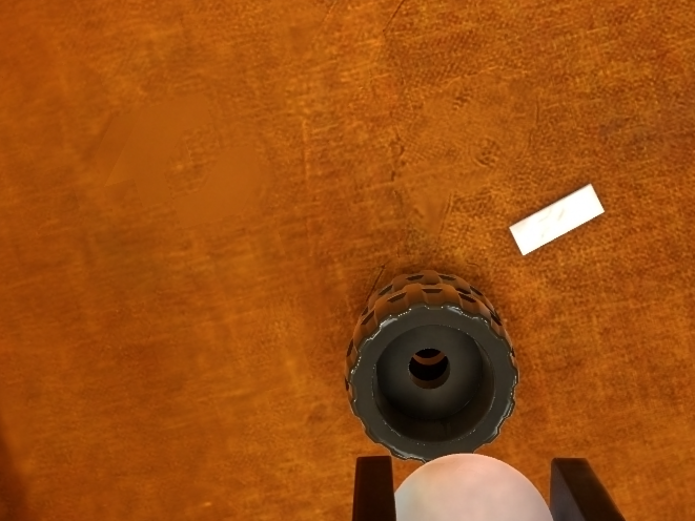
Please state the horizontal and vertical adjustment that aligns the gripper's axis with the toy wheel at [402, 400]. To line the gripper up with the toy wheel at [402, 400] in its own frame, it should move 1.0 cm to the left and 2.0 cm down.
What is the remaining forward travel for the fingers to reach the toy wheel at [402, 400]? Around 11.9 cm to go.
